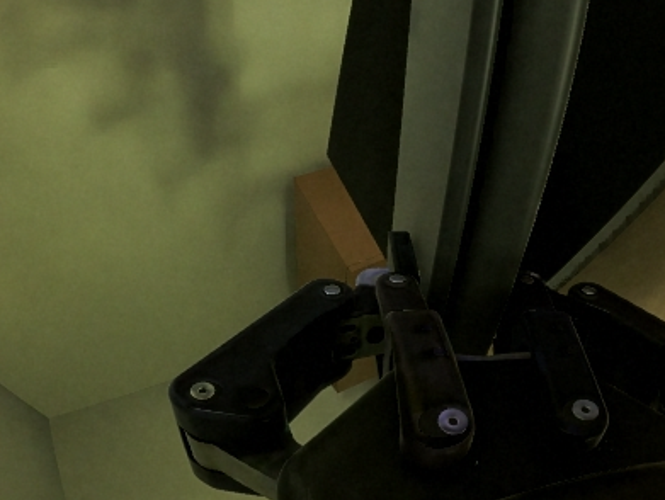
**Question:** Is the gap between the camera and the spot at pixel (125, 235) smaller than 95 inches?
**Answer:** Yes

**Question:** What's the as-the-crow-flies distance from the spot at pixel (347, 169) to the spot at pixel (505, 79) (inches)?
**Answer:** 20.7 inches

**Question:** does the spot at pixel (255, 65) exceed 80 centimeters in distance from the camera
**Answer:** Yes

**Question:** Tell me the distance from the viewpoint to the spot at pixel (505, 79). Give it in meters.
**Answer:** 0.073 meters

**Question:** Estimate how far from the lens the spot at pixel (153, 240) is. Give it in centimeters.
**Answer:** 153.3 centimeters

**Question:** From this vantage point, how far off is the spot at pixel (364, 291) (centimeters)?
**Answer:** 12.8 centimeters

